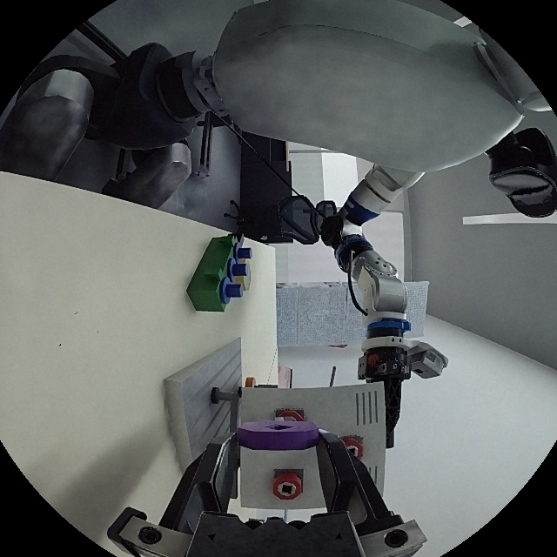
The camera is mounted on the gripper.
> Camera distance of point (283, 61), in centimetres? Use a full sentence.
The distance between the lens and point (283, 61) is 10.3 centimetres.
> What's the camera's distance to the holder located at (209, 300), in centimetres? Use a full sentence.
The camera sees the holder located at (209, 300) at a depth of 17.4 centimetres.
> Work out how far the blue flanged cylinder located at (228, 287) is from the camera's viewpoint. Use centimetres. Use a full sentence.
From the lens, the blue flanged cylinder located at (228, 287) is about 17.8 centimetres away.
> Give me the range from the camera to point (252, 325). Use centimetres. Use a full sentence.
In this image, the depth of point (252, 325) is roughly 42.9 centimetres.
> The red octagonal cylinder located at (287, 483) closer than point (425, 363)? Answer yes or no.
yes
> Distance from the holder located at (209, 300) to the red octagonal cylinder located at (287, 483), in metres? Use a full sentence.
Measured in 3D, the distance from the red octagonal cylinder located at (287, 483) to the holder located at (209, 300) is 0.163 metres.
